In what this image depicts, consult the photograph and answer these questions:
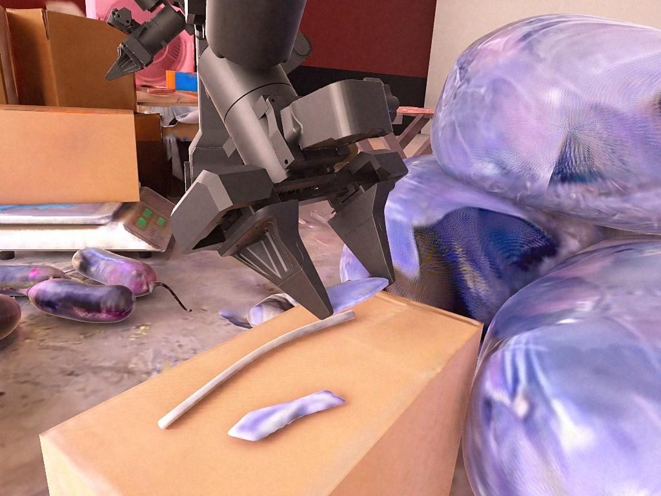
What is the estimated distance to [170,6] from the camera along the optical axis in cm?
96.8

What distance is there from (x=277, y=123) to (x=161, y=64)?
1.54m

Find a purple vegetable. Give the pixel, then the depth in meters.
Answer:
[97,305], 0.618 meters

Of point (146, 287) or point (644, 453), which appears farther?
point (146, 287)

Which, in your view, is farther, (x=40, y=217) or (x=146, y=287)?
(x=40, y=217)

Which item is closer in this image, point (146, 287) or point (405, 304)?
point (405, 304)

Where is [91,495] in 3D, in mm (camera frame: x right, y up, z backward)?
(-99, -103, -188)

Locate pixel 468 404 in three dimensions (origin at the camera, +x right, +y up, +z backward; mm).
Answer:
(106, -121, -349)

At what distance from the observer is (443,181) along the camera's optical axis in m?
0.55

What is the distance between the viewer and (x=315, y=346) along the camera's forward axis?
0.991ft

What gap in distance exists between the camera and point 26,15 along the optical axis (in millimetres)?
1056

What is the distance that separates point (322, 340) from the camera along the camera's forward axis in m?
0.31

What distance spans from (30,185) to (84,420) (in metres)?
0.77

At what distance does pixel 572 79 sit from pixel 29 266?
76.7cm

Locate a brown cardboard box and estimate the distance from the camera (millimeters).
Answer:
(93, 163), 863 millimeters

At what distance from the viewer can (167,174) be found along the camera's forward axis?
1.30m

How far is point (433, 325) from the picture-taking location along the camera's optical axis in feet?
1.12

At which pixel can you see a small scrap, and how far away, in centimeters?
[351, 297], 29.7 centimeters

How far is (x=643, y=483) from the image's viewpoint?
223mm

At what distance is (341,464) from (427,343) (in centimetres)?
12.9
